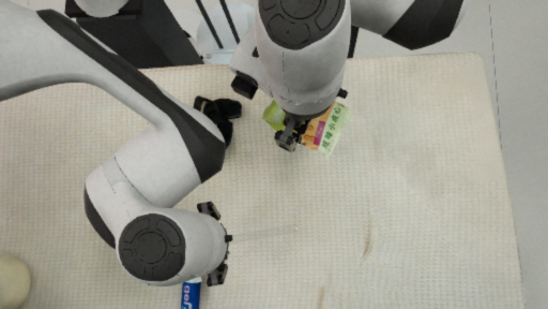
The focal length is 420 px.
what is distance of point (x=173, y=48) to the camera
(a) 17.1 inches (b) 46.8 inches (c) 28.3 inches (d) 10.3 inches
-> b
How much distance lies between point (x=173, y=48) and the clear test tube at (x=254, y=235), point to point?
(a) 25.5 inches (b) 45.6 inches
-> a
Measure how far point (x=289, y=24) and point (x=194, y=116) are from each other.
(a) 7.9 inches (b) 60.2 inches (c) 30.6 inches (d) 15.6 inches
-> a
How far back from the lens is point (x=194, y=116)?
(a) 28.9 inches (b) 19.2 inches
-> b
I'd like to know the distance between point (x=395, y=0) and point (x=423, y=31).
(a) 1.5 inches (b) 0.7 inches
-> a
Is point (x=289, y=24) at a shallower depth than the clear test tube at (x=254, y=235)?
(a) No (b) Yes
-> b
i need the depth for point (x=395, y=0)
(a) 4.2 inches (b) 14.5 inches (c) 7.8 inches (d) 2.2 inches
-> b
